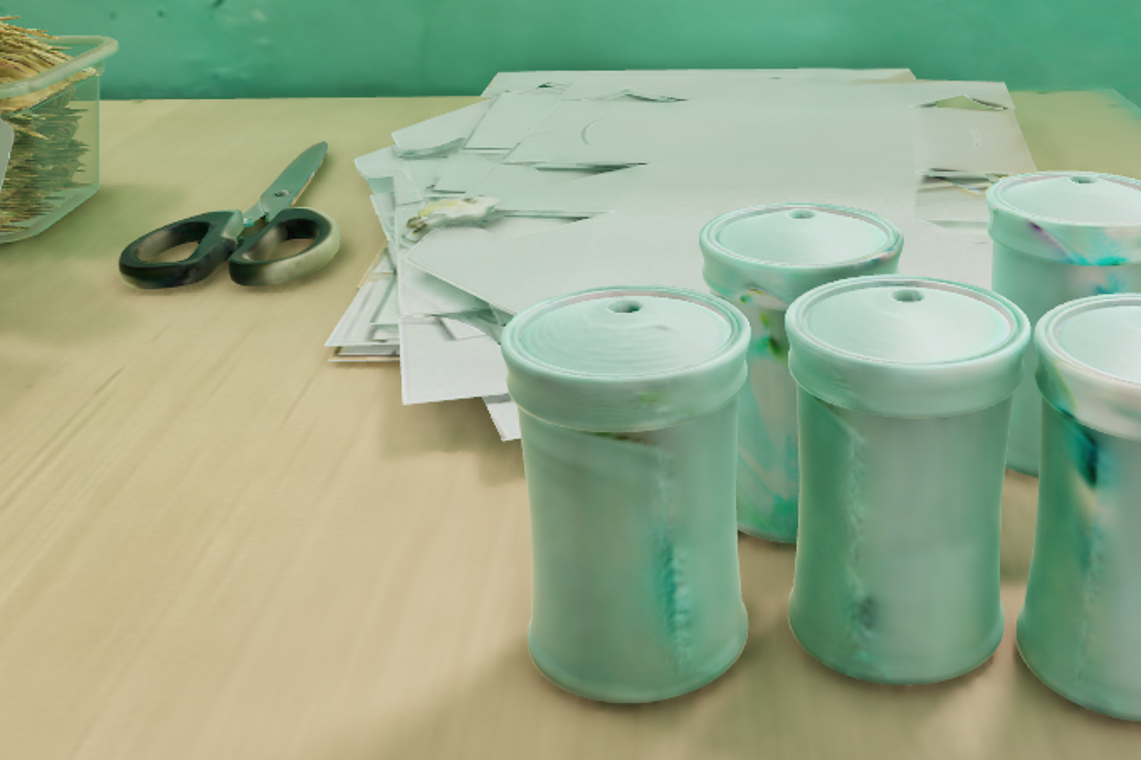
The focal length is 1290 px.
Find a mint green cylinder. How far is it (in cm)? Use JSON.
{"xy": [632, 609], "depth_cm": 26.8}
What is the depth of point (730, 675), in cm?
28.4
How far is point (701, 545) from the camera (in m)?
0.27
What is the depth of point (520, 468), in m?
0.37
